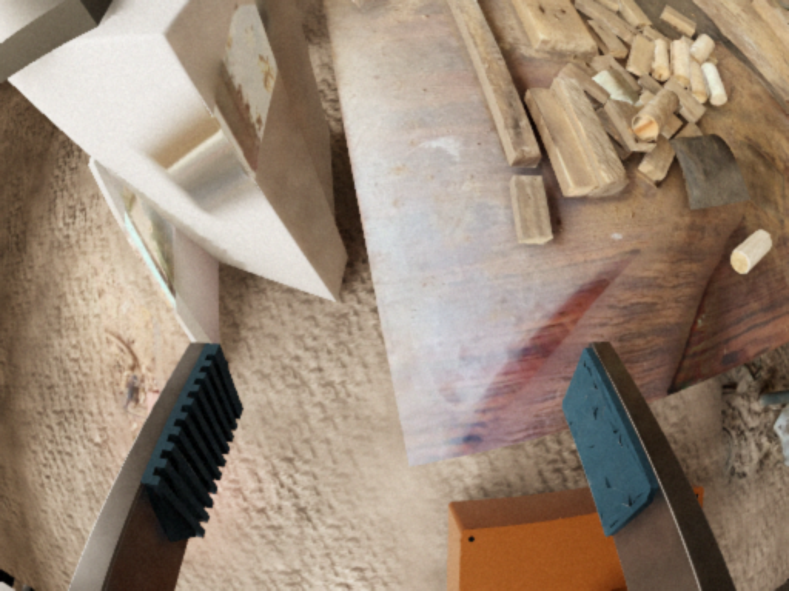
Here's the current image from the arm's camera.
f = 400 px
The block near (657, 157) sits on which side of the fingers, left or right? Right.
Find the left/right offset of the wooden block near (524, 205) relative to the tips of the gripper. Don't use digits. Eighty-three millimetres to the right.
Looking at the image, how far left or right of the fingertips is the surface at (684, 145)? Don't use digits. Two hundred forty-five millimetres to the right.
